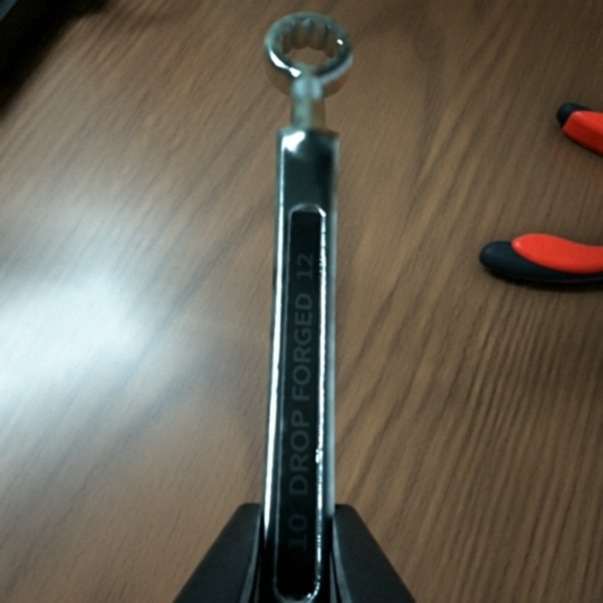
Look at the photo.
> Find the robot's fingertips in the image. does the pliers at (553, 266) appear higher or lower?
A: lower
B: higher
B: higher
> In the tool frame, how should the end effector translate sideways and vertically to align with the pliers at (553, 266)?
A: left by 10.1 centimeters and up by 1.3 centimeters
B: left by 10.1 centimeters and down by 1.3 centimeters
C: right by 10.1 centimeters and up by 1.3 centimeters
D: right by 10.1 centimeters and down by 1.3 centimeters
D: right by 10.1 centimeters and down by 1.3 centimeters
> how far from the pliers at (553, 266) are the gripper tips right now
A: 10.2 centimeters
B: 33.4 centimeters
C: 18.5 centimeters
C: 18.5 centimeters
